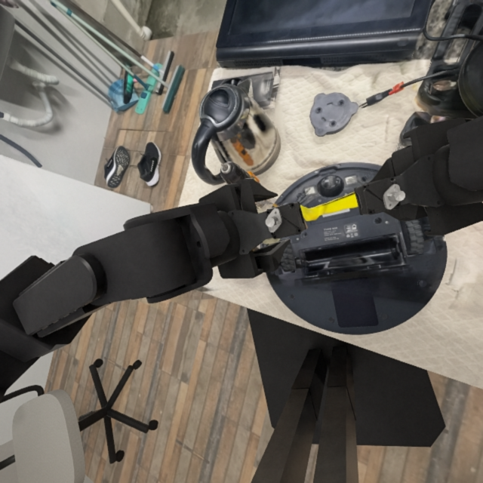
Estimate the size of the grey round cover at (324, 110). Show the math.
True size ≈ 9.8 cm
Endpoints: (313, 101), (346, 126)
Size in the image = √((346 - 313)² + (126 - 101)²) = 41 px
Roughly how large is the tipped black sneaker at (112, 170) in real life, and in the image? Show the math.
True size ≈ 30.7 cm
Endpoints: (107, 185), (122, 146)
Size in the image = √((122 - 107)² + (185 - 146)²) = 42 px
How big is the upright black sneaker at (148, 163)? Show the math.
True size ≈ 30.4 cm
Endpoints: (146, 184), (151, 141)
Size in the image = √((151 - 146)² + (184 - 141)²) = 43 px
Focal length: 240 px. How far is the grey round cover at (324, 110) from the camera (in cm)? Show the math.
Distance = focal length · true size / size in the image = 240 · 9.8 / 41 = 57.4 cm
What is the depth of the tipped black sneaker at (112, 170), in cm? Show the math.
Distance = focal length · true size / size in the image = 240 · 30.7 / 42 = 175.4 cm
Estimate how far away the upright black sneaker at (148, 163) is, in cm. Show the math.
Distance = focal length · true size / size in the image = 240 · 30.4 / 43 = 169.7 cm
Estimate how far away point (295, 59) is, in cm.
58.1
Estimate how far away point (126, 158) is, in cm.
182.6
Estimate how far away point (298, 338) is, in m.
1.003
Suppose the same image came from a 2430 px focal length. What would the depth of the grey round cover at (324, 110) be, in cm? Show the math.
Distance = focal length · true size / size in the image = 2430 · 9.8 / 41 = 580.8 cm
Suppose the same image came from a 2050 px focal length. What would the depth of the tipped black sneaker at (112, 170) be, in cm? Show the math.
Distance = focal length · true size / size in the image = 2050 · 30.7 / 42 = 1498.5 cm
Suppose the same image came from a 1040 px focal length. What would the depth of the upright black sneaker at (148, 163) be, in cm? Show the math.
Distance = focal length · true size / size in the image = 1040 · 30.4 / 43 = 735.3 cm
